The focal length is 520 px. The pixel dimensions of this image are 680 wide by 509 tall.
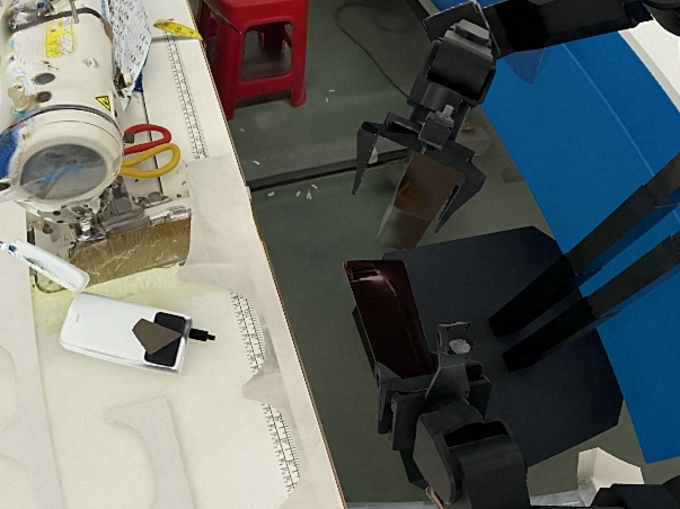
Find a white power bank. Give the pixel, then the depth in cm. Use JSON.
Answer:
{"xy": [105, 340], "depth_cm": 52.8}

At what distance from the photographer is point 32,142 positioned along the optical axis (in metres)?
0.391

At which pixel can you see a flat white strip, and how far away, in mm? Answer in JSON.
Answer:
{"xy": [215, 258], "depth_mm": 632}

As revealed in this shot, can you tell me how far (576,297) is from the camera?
4.489ft

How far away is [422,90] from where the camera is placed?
21.12 inches

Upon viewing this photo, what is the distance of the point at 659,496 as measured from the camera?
417 mm

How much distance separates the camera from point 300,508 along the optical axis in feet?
1.670

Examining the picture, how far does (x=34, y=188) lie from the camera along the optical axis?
438 millimetres

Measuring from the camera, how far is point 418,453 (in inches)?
17.74

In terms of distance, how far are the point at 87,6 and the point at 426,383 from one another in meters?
0.545

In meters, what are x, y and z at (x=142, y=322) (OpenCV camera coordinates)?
(-0.217, 0.072, 0.544)

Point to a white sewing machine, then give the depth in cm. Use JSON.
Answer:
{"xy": [42, 26], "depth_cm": 47.1}

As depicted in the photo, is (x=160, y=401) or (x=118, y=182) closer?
(x=160, y=401)

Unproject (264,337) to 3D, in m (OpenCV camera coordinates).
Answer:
(-0.087, 0.096, 0.595)

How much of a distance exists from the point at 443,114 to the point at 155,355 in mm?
386

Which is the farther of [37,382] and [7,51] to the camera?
[37,382]

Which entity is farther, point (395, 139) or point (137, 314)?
point (395, 139)

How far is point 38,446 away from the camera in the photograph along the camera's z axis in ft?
1.563

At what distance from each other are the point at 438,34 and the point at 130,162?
1.538 ft

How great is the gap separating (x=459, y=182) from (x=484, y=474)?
1.050 feet
